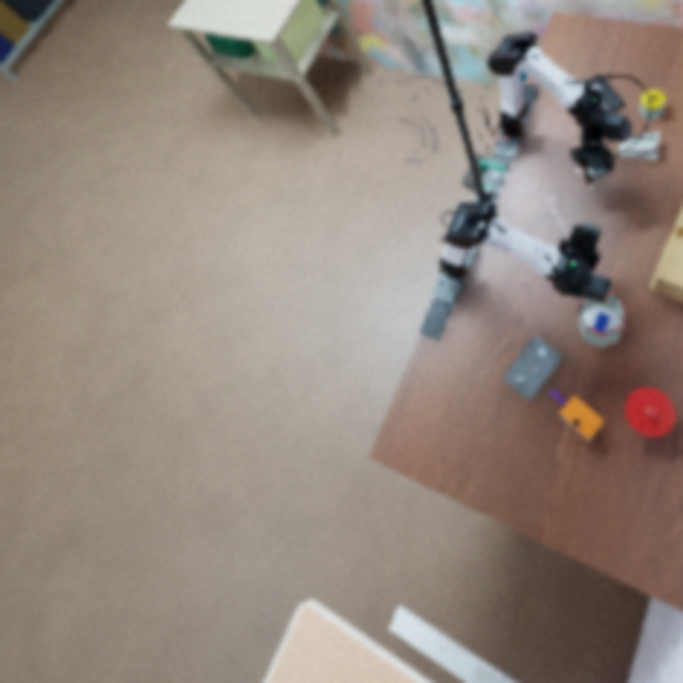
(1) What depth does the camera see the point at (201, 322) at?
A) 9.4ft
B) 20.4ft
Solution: A)
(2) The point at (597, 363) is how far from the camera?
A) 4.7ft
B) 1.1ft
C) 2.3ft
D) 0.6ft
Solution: A)
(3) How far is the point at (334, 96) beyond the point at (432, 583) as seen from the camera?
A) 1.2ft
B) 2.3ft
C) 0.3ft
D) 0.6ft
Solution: B)
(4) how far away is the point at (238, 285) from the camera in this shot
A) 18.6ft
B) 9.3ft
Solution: B)
